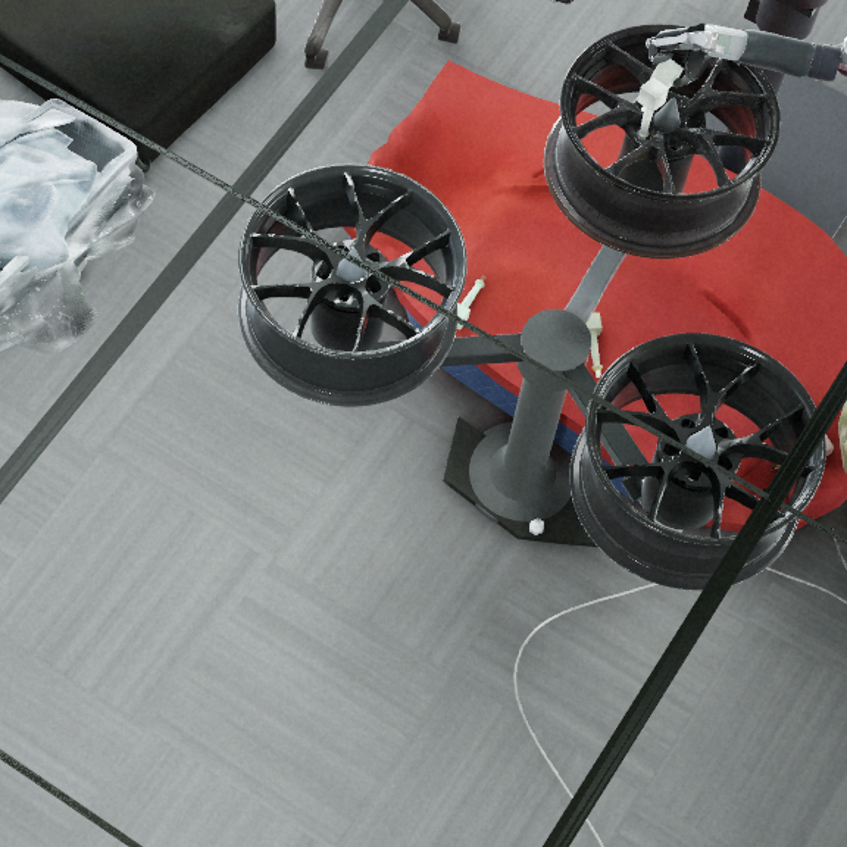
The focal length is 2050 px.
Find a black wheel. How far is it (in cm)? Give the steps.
Pixel: (613, 200)
Endpoints: (560, 108), (759, 174)
Apparent span = sqrt((759 - 560)**2 + (174 - 108)**2) = 210 px
True span ~ 42.1 cm
Depth = focal length * true span / apparent span = 2050 * 42.1 / 210 = 411.0 cm
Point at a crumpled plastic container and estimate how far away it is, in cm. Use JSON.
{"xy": [34, 191], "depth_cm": 498.2}
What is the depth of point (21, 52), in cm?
530.6
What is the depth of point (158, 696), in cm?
467.2
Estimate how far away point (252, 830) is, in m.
4.529
